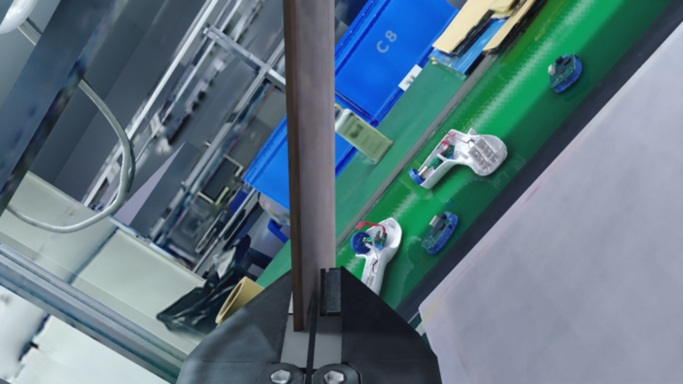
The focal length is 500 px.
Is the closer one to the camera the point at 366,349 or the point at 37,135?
the point at 366,349

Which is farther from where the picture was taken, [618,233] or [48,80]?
[48,80]

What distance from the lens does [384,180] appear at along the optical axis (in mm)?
811

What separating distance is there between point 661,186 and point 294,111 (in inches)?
11.13

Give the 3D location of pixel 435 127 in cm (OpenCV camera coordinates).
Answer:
(14.0, -9.7, 75.5)

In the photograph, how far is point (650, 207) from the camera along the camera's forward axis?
0.289 metres

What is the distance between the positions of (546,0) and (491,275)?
474mm

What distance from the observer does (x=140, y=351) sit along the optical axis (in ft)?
2.835

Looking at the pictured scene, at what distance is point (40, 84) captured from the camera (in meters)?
0.660

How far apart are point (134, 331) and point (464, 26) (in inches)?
30.55

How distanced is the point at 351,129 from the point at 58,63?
0.467 meters

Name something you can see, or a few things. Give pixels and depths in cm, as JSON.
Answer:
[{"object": "flat carton", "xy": [493, 42], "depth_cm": 71.6}, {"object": "hose", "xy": [127, 153], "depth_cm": 76.6}]

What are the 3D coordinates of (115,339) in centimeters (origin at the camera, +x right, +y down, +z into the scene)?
(-38.6, 25.2, 86.1)

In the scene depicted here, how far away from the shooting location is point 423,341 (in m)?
0.095

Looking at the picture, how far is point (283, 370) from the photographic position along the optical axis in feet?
0.286

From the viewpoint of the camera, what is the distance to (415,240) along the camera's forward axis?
576 mm

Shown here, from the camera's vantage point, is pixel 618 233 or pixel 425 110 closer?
pixel 618 233

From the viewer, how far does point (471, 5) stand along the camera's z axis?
910 mm
